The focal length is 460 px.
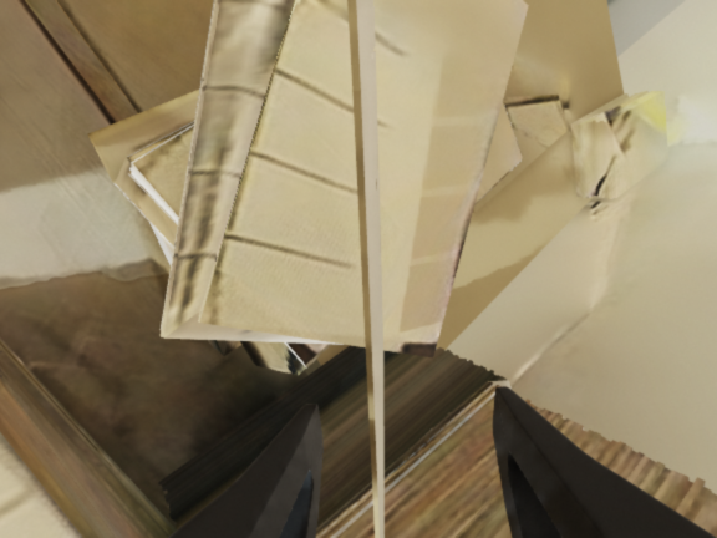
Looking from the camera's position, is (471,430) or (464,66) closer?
(464,66)

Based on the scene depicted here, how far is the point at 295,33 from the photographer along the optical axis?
30.1cm

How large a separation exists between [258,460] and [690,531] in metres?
0.07

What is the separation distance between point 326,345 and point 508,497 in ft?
1.04

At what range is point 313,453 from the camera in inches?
4.07

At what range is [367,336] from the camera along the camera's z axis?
109mm

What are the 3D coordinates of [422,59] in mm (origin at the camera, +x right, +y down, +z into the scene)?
(50, -162, 352)

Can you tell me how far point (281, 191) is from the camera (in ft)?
1.03

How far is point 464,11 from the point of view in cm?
36.5

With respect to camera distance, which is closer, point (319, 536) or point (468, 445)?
point (319, 536)

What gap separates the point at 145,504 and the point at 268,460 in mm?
467

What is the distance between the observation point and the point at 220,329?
0.33 meters

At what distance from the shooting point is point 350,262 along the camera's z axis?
350 millimetres

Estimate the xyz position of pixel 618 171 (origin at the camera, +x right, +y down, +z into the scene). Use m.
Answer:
(0.473, -0.178, 0.797)

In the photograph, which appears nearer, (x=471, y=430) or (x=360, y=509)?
(x=360, y=509)

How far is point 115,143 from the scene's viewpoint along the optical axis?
385 millimetres

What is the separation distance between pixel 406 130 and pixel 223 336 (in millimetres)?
203
